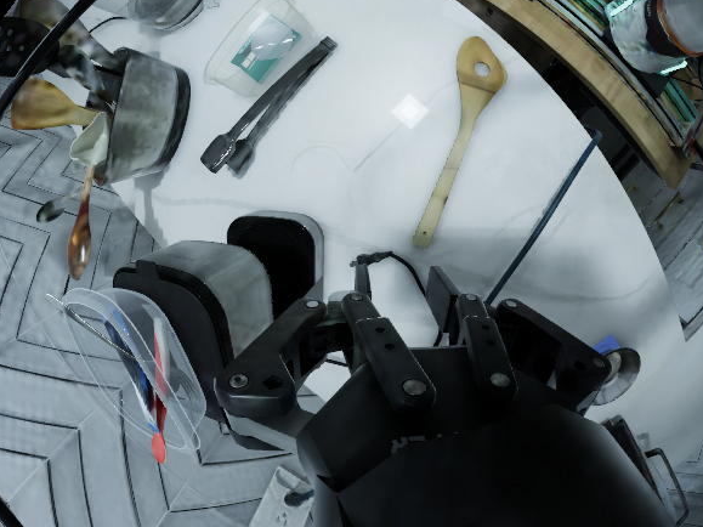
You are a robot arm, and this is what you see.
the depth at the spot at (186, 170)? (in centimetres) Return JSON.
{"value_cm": 46.0}
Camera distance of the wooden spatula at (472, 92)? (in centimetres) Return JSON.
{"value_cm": 32.1}
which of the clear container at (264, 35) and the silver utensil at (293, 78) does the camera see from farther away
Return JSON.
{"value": "silver utensil"}
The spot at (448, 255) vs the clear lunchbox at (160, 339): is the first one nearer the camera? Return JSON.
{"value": false}
